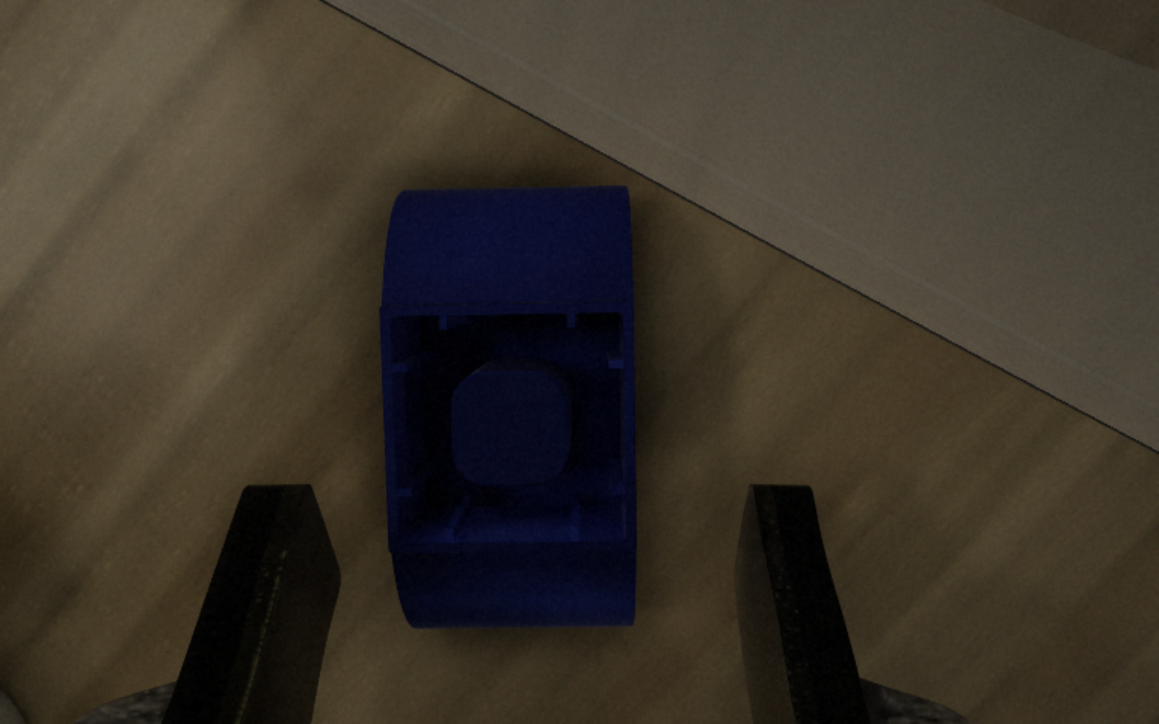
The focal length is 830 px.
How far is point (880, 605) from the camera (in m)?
0.13
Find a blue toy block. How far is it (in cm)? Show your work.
Pixel: (480, 266)
Edge pixels: (505, 187), (510, 627)
Size in the image = √((510 − 505)² + (627 − 187)²) = 440 px
Physical size ≈ 6.0 cm
Depth = focal length × physical size / size in the image = 830 × 6.0 / 440 = 11.3 cm
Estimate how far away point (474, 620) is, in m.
0.12
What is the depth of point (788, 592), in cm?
8.8
